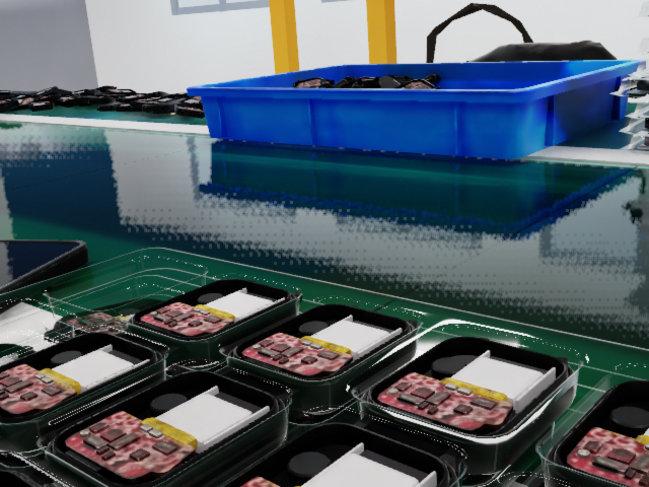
the blue plastic bin @ (526, 98) camera distance: 21.3 inches.
farther target (the spot at pixel (48, 240), the spot at pixel (428, 167)): The spot at pixel (428, 167).
depth at the spot at pixel (463, 109): 22.8 inches.
